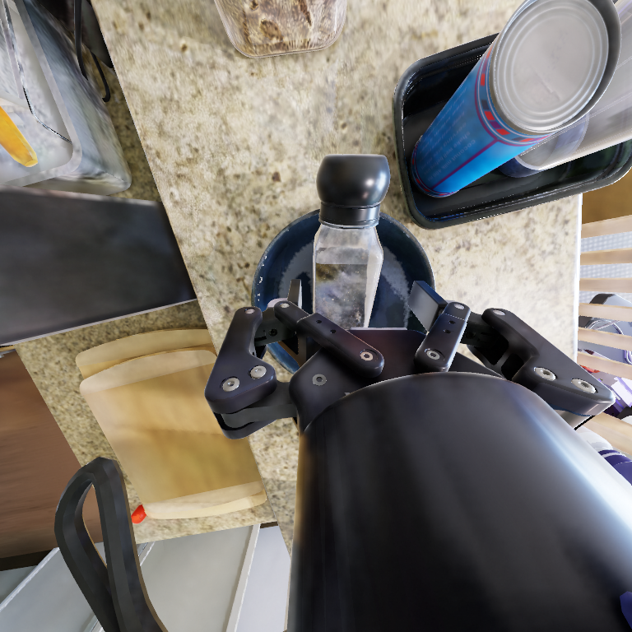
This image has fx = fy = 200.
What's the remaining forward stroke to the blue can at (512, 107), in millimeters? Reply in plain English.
The blue can at (512, 107): 21 mm.
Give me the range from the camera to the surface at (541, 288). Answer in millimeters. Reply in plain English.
It's about 259 mm away.
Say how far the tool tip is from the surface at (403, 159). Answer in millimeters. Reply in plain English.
Estimated at 136 mm.
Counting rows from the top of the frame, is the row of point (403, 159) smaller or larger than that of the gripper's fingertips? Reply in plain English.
The row number is smaller for point (403, 159).
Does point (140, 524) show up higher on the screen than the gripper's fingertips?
No.
